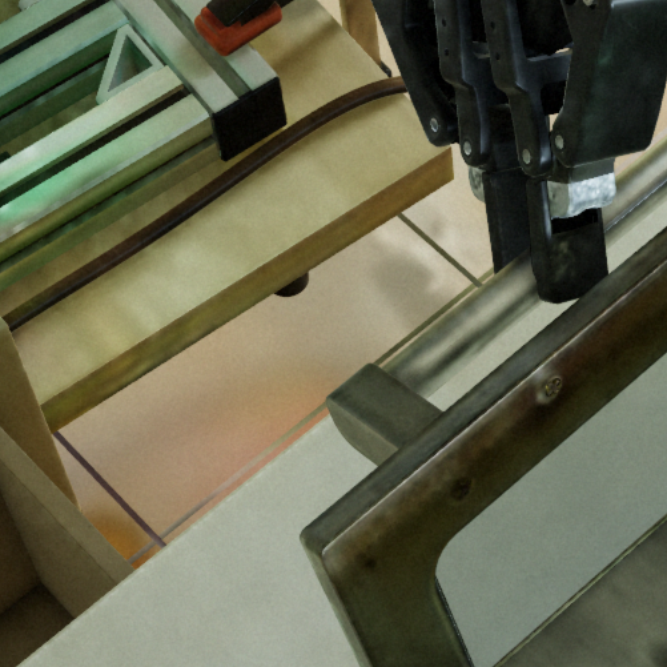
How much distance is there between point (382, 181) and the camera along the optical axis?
46.51 inches

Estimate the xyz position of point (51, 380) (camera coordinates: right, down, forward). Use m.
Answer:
(-0.134, 0.022, 1.139)

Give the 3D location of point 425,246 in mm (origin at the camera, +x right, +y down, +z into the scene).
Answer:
(81, -76, 2093)

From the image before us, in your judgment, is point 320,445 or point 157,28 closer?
point 320,445

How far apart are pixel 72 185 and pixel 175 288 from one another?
2.76 inches

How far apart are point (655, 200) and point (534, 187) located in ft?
0.151

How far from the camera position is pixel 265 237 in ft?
3.839

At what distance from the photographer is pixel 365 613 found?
0.647 metres

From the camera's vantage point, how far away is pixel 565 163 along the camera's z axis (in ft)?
2.161

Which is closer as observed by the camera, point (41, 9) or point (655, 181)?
point (655, 181)

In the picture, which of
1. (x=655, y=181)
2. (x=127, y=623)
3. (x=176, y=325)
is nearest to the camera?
(x=655, y=181)

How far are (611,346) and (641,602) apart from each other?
9.0 centimetres

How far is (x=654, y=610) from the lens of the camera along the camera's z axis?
0.598 m

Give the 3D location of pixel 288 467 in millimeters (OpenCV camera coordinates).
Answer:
(-17, 52, 923)

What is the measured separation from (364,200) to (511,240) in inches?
18.54

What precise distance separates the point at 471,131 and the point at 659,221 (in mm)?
281

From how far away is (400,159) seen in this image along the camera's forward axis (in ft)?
3.896

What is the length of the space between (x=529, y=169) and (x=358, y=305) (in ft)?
4.566

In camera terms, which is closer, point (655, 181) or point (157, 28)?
point (655, 181)

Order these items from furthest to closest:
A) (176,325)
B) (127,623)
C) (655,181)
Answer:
(176,325), (127,623), (655,181)

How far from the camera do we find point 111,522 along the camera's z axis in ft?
6.493

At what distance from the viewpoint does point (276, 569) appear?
90.0 centimetres

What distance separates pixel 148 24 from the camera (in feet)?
3.913
